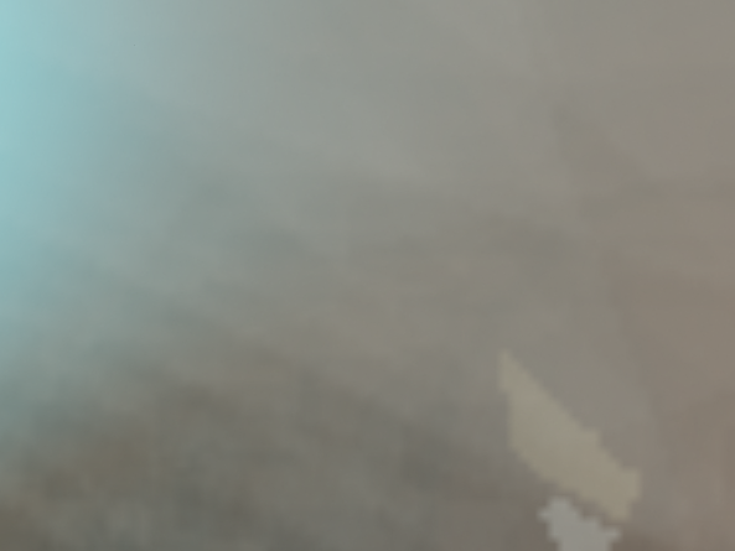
From the camera, how far is point (552,505)? Round it. Approximately 4 inches
Say whether point (122,508) is located less than 3 inches from the camera that shot this. (yes/no) No
Where along the depth axis is point (96,73), counting from the camera? Round it. Approximately 4 inches
Say the depth of point (486,462). Round it. Approximately 4 inches
